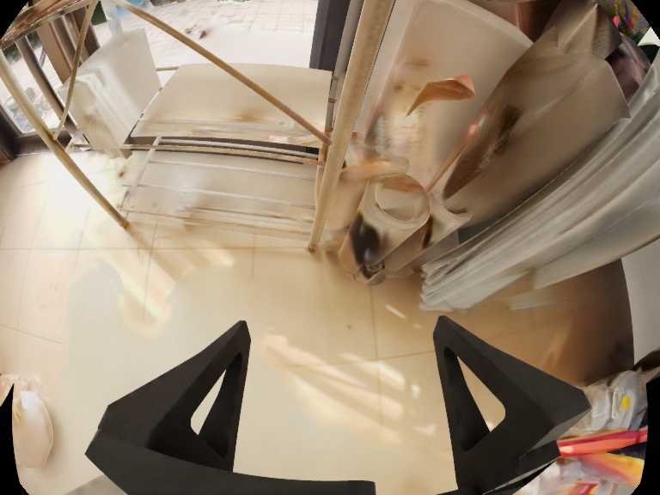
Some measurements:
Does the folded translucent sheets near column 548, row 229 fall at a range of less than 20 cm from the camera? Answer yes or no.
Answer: no
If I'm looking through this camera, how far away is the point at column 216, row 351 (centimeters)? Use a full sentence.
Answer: The camera depth at the point at column 216, row 351 is 8.5 cm.
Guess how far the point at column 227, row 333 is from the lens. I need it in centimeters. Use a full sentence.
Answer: Judging by eye, the point at column 227, row 333 is 10.0 cm from the camera.
